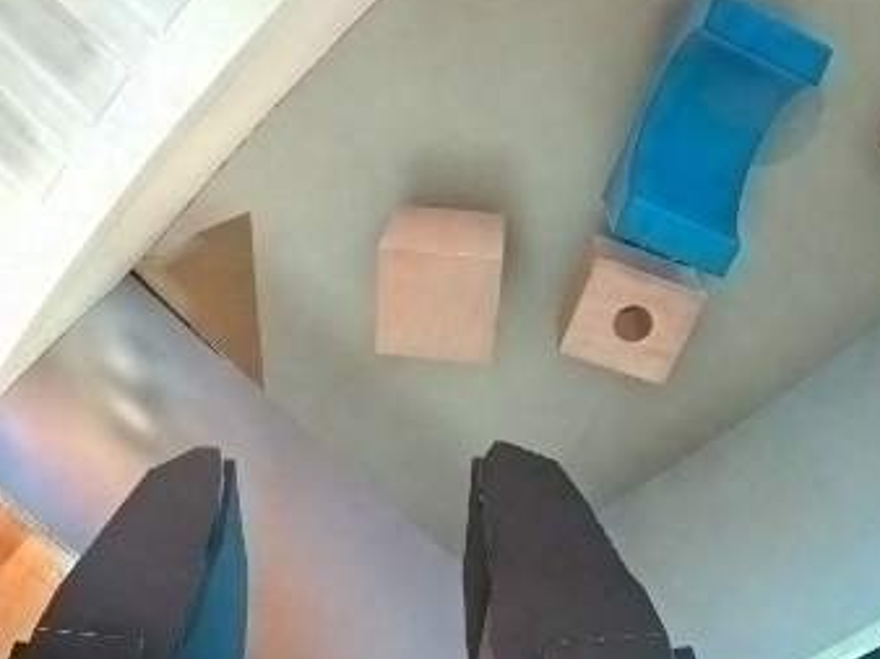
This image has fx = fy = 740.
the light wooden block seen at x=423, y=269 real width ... 29 millimeters
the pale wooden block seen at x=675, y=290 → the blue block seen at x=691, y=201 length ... 24 millimeters
